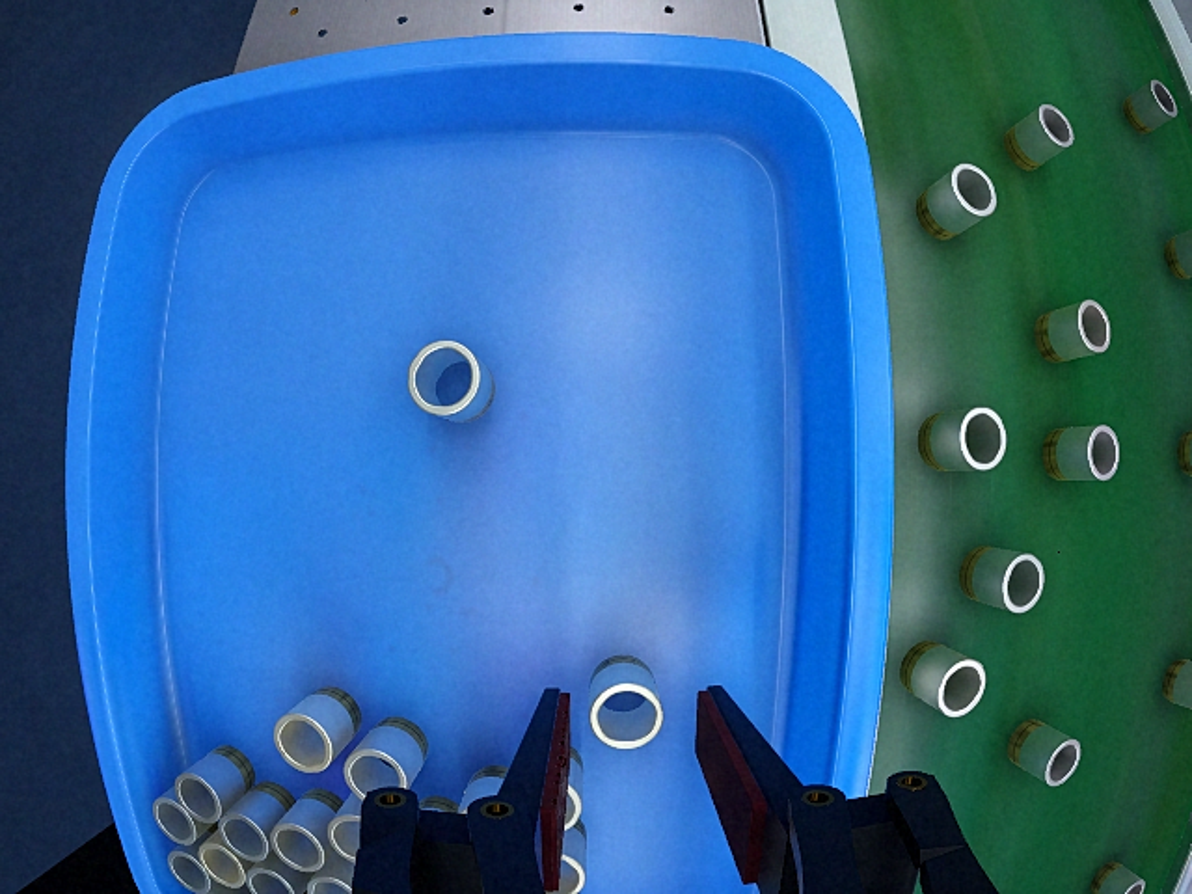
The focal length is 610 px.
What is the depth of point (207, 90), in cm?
18.0
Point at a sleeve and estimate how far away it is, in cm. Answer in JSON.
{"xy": [602, 684], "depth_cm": 18.3}
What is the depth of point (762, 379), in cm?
21.1
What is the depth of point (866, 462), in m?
0.176
